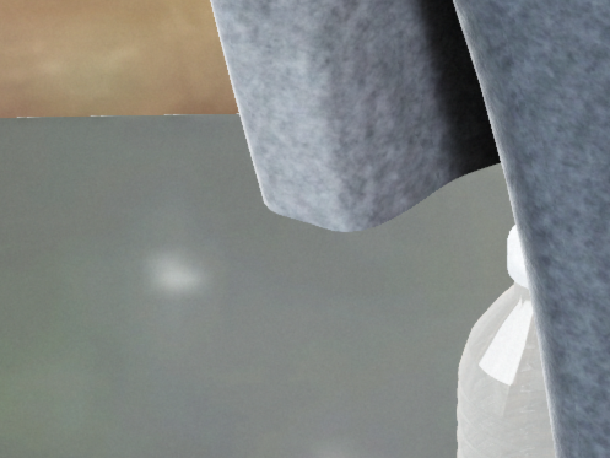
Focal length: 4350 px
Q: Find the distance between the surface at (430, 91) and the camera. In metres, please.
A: approx. 1.04 m
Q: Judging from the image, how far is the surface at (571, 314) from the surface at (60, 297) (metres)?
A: approx. 0.77 m
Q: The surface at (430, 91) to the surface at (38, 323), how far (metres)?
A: approx. 0.74 m
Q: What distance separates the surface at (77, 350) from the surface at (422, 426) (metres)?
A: approx. 0.15 m
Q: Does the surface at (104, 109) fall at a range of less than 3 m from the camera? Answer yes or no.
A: yes
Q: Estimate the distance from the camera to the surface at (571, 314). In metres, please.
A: approx. 1.03 m
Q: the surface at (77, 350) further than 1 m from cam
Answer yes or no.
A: yes
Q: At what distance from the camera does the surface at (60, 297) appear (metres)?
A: approx. 1.78 m
